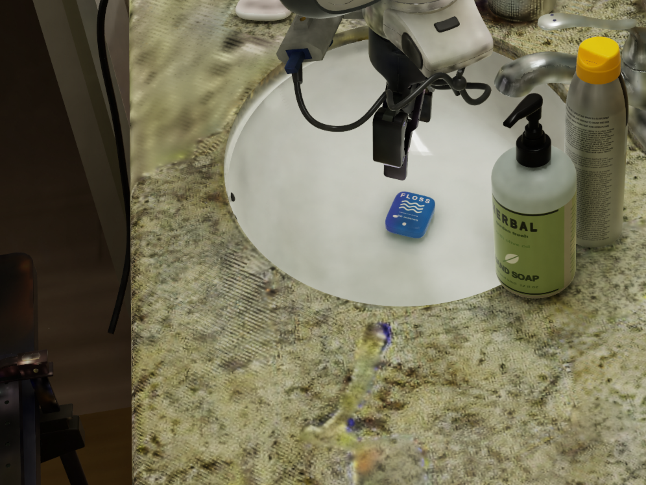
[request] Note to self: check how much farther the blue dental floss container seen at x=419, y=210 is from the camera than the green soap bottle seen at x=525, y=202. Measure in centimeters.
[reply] 36.3
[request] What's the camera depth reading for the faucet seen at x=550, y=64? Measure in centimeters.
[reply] 127.0
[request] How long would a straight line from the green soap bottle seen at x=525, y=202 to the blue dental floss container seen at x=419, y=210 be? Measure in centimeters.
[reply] 36.8
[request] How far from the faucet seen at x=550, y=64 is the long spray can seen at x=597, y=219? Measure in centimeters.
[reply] 17.5
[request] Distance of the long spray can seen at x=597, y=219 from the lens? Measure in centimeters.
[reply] 117.4
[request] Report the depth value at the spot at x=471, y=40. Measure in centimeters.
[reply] 114.1
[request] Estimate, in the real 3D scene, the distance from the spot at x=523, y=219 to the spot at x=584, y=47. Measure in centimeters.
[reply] 14.4
